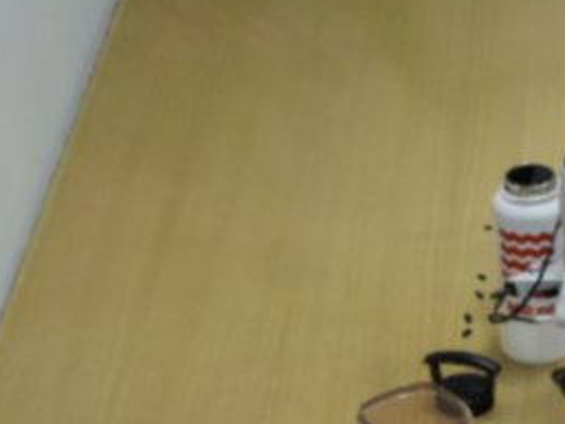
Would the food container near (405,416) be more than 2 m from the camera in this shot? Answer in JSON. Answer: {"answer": true}
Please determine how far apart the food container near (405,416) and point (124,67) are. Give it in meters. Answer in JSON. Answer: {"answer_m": 1.1}
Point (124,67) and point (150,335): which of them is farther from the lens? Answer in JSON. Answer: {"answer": "point (124,67)"}
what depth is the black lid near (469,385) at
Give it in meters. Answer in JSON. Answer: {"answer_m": 3.6}
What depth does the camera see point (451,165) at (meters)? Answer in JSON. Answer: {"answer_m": 4.1}
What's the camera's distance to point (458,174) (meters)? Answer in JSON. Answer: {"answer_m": 4.1}
